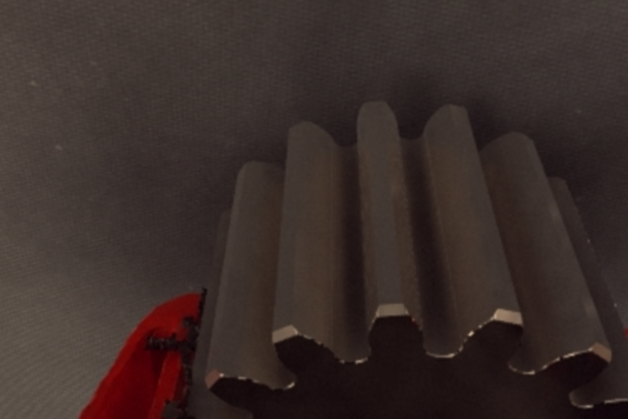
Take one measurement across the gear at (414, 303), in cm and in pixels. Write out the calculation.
True span ~ 4.5 cm
Edges: (205, 303), (614, 303)
Apparent span = 614 - 205 = 409 px
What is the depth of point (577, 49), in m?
0.098
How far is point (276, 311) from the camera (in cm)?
6.7
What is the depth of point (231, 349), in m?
0.071
